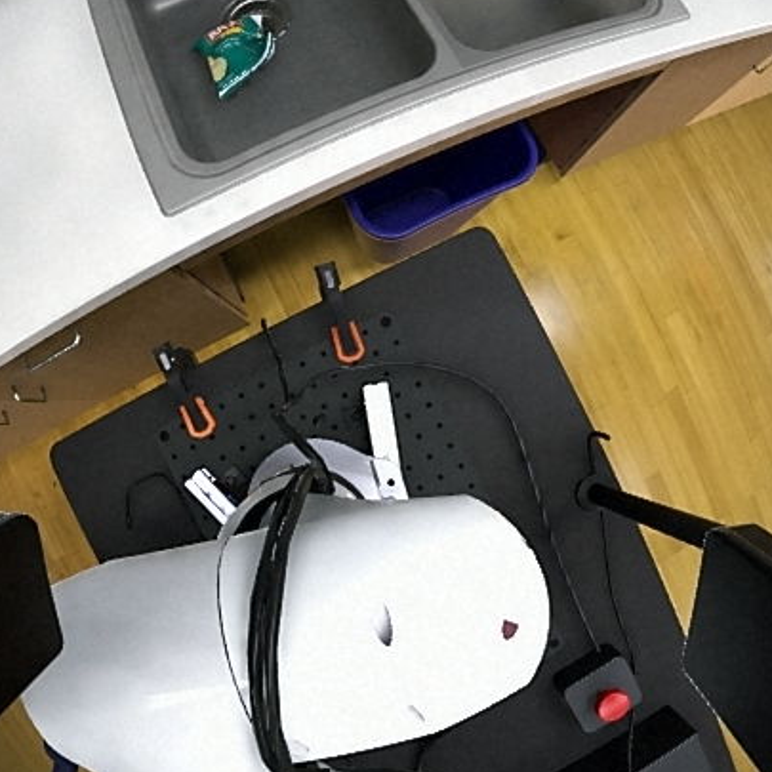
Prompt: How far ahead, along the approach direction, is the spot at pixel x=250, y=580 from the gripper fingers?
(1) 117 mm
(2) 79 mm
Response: (1)

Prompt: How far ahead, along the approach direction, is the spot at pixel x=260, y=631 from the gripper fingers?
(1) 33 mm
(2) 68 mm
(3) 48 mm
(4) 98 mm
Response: (4)

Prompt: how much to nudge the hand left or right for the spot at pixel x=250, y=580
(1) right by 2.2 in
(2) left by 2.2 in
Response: (2)

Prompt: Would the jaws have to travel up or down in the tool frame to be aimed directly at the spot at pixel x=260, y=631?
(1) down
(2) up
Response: (1)

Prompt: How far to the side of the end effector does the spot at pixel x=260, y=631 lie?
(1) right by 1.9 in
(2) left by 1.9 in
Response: (2)

